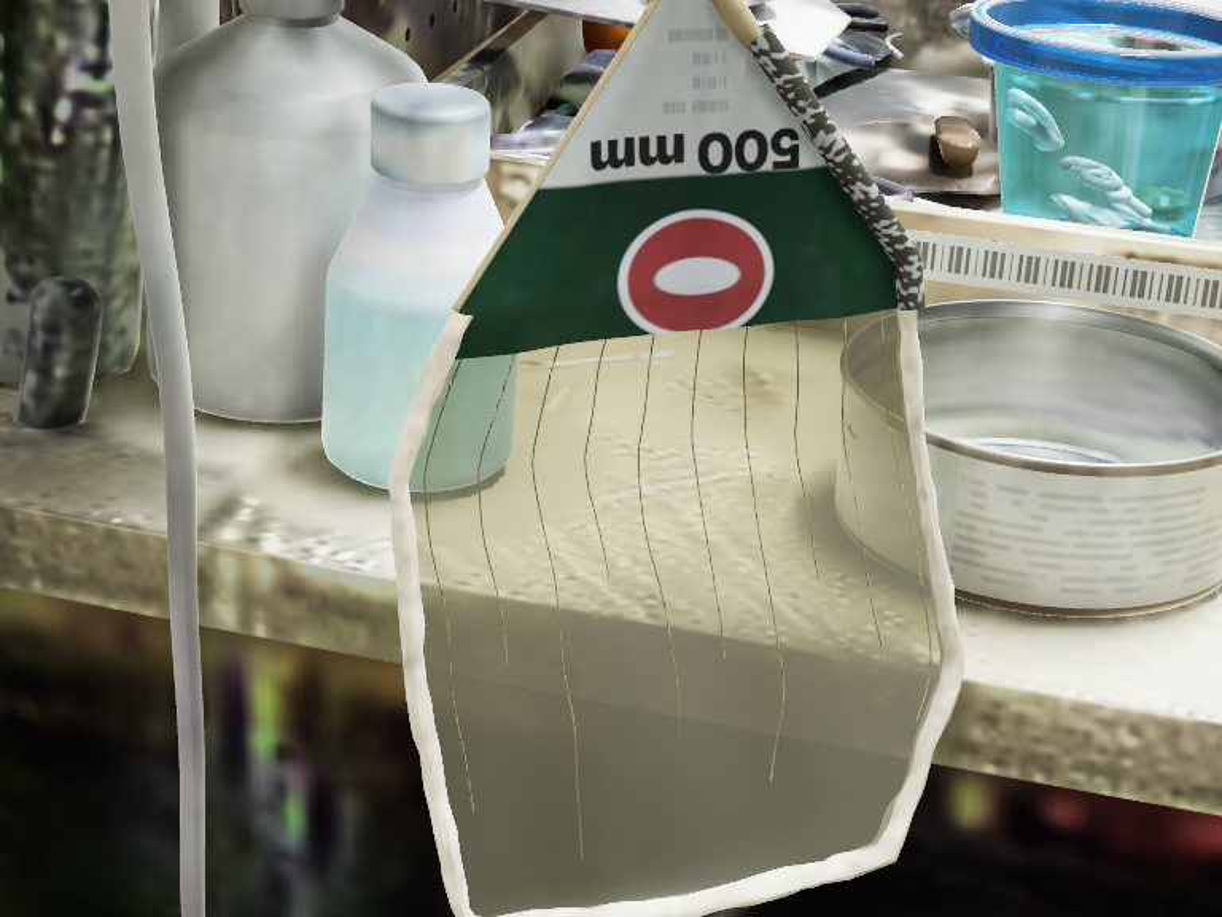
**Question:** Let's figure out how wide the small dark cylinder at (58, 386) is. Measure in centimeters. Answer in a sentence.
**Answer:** A grasp on the small dark cylinder at (58, 386) requires a jaw opening of about 1.5 centimetres.

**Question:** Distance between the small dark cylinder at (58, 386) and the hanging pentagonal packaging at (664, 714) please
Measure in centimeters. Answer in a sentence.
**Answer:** The small dark cylinder at (58, 386) and the hanging pentagonal packaging at (664, 714) sit about 16.9 centimetres from each other.

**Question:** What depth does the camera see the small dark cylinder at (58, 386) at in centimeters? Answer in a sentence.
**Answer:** From the viewpoint of this photo, the small dark cylinder at (58, 386) is 47.1 centimetres away.

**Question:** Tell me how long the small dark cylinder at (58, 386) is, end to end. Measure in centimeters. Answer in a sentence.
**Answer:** From one end to the other, the small dark cylinder at (58, 386) is roughly 3.4 centimetres.

